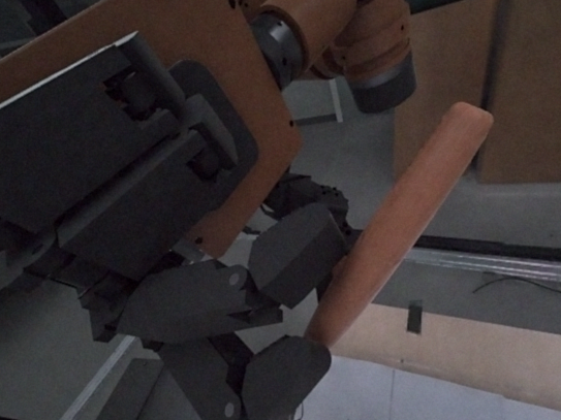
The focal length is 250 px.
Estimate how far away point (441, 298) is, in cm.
100.8
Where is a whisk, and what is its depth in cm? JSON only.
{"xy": [341, 314], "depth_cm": 9.4}
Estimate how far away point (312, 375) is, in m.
0.090
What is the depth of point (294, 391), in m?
0.087
